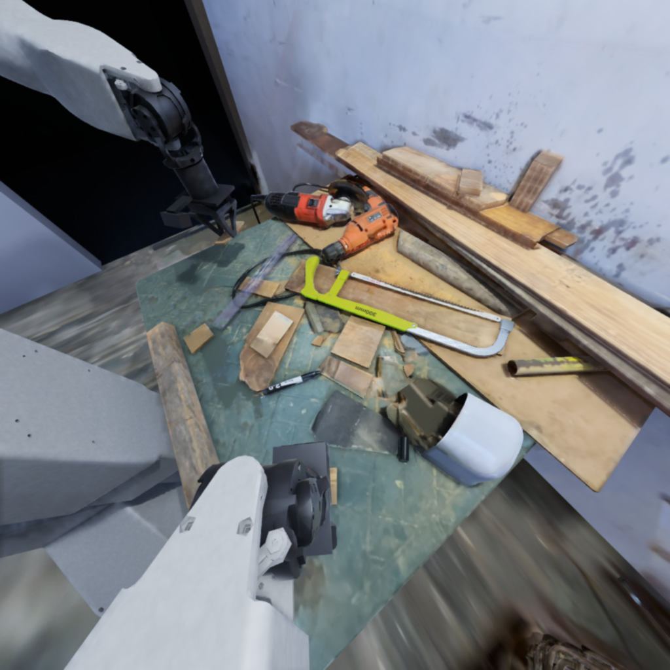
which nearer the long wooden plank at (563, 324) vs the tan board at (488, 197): The long wooden plank
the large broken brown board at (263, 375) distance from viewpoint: 43.9 cm
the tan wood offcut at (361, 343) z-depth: 45.3 cm
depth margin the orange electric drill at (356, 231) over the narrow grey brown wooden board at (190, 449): 18.4 cm
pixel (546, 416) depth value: 36.4 cm
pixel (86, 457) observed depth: 31.8 cm
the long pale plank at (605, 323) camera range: 35.1 cm
